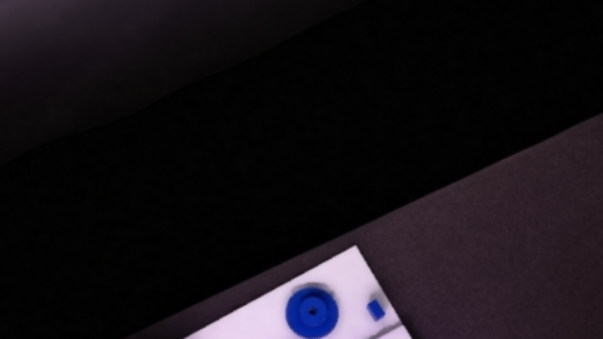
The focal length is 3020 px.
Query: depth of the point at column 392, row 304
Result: 11.7 feet
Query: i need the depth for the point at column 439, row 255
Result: 11.7 feet
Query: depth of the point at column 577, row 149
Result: 11.9 feet
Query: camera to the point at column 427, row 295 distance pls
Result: 11.7 feet
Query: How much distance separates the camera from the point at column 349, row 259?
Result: 11.7 feet
